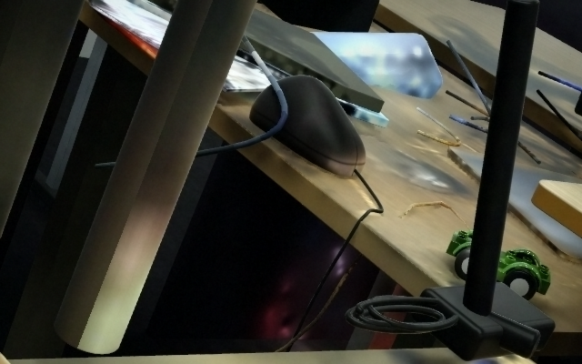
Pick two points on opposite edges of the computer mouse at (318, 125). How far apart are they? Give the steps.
Physical size ≈ 6.9 cm
Endpoints: (299, 155), (337, 99)
Size in the image = √((337 - 299)² + (155 - 99)²) = 68 px
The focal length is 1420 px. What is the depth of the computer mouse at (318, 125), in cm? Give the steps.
Distance = focal length · physical size / size in the image = 1420 · 6.9 / 68 = 144.1 cm
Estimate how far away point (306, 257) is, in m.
2.706
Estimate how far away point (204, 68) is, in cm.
59.9
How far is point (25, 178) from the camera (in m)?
2.146
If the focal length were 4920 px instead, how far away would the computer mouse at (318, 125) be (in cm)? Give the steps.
Distance = focal length · physical size / size in the image = 4920 · 6.9 / 68 = 499.2 cm
